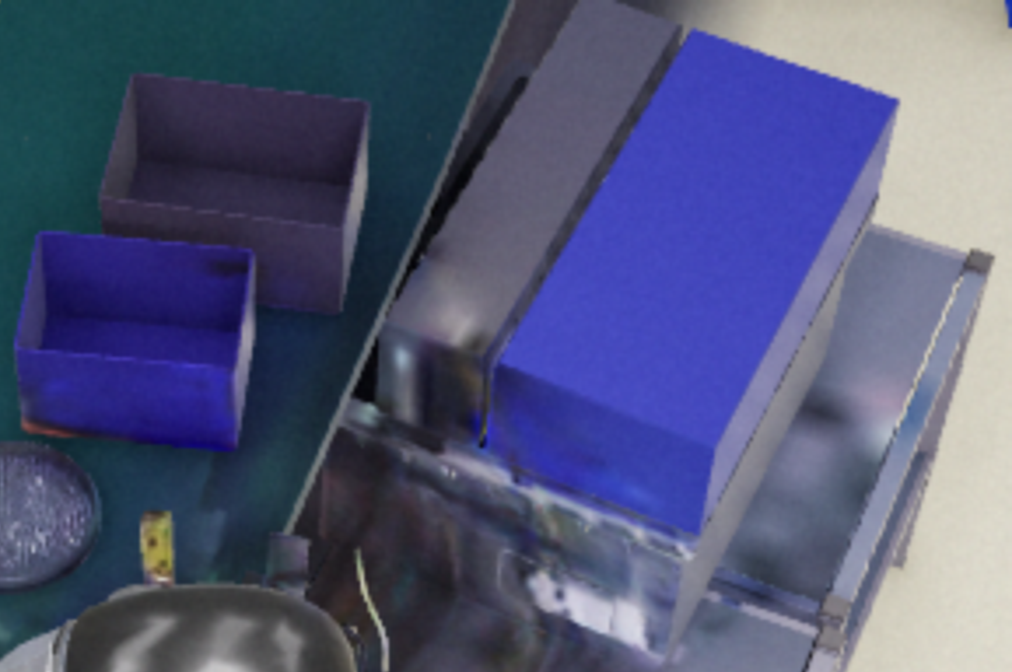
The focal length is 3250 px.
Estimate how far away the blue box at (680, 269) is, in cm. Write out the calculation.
True size ≈ 18.8 cm
Edges: (581, 218), (804, 334)
Size in pixels = √((804 - 581)² + (334 - 218)²) = 251 px
Depth = focal length · true size / size in pixels = 3250 · 18.8 / 251 = 243.4 cm
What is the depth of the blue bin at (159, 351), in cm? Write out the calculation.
True size ≈ 15.8 cm
Edges: (18, 330), (251, 351)
Size in pixels = √((251 - 18)² + (351 - 330)²) = 234 px
Depth = focal length · true size / size in pixels = 3250 · 15.8 / 234 = 219.4 cm
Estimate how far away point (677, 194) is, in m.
2.37
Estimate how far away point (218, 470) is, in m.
2.20
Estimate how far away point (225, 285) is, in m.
2.23
